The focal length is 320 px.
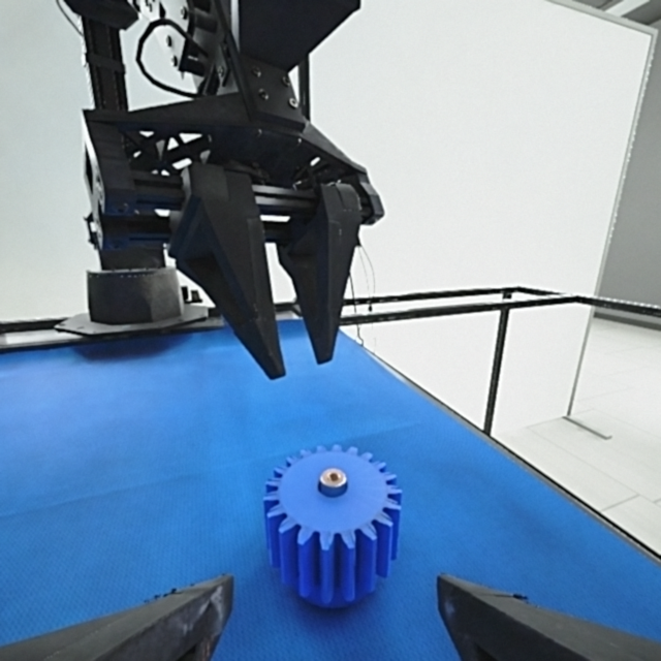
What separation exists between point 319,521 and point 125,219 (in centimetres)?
15.6

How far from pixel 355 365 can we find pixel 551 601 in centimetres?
29.6

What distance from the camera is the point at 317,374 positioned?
0.397m

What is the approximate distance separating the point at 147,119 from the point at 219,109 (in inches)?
1.17

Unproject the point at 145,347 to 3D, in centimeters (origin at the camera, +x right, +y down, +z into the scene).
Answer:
(-27.8, 2.6, 48.3)

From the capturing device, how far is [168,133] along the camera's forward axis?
13.4 cm

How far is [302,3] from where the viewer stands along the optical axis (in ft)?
0.431

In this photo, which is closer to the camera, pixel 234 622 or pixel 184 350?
pixel 234 622

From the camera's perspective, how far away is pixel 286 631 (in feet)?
0.452

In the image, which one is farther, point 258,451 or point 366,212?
point 258,451

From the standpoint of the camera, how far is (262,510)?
19.9 centimetres

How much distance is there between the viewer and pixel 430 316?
0.672 m

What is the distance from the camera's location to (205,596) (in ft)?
0.316

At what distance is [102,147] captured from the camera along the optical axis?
4.64 inches

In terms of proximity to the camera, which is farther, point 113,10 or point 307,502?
point 113,10

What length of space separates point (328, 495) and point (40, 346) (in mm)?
512

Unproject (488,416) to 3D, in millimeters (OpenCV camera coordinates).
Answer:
(527, 289, 1077)
